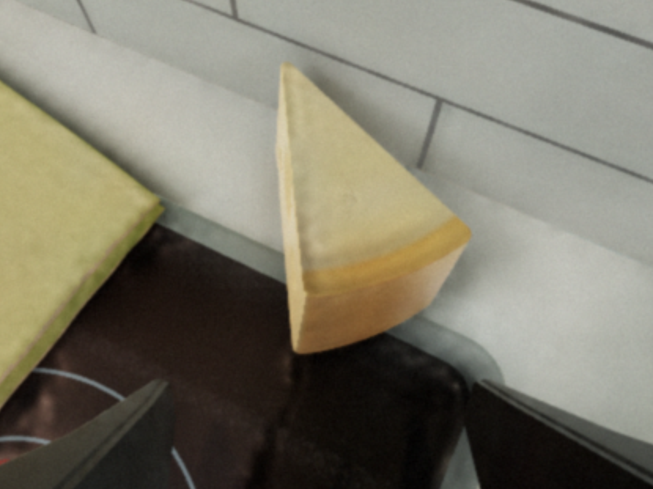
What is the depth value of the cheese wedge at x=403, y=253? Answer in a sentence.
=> The z-distance from the camera to the cheese wedge at x=403, y=253 is 13.7 cm.
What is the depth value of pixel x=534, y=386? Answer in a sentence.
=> The z-distance from the camera to pixel x=534, y=386 is 17.0 cm.
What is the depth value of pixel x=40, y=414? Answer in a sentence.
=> The z-distance from the camera to pixel x=40, y=414 is 16.0 cm.
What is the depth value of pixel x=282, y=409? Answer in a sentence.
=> The z-distance from the camera to pixel x=282, y=409 is 16.2 cm.
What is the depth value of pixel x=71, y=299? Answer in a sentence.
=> The z-distance from the camera to pixel x=71, y=299 is 16.5 cm.
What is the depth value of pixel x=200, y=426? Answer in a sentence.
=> The z-distance from the camera to pixel x=200, y=426 is 16.0 cm.
